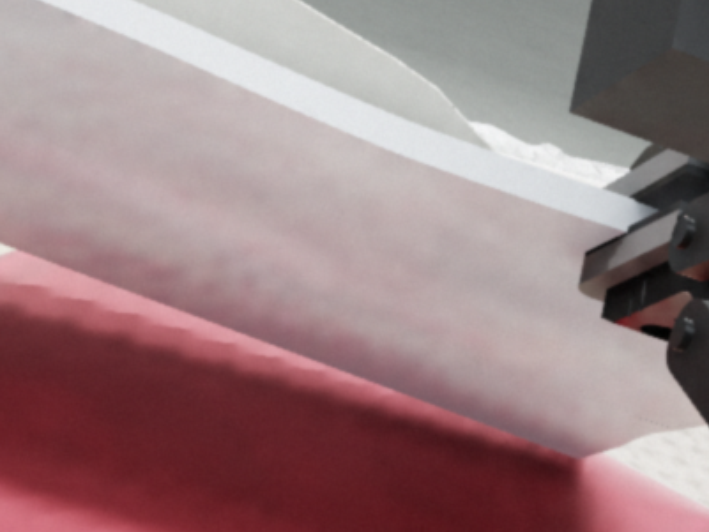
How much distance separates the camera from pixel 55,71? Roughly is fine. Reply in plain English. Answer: The distance from the camera to pixel 55,71 comes out to 0.51 m.
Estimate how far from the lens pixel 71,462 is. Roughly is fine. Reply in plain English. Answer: Pixel 71,462 has a depth from the camera of 0.56 m.
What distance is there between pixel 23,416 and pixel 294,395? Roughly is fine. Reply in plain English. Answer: As the crow flies, pixel 23,416 to pixel 294,395 is 0.08 m.
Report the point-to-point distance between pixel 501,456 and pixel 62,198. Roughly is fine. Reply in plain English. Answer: Straight-line distance, pixel 501,456 to pixel 62,198: 0.12 m.
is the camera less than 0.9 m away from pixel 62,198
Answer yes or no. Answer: yes
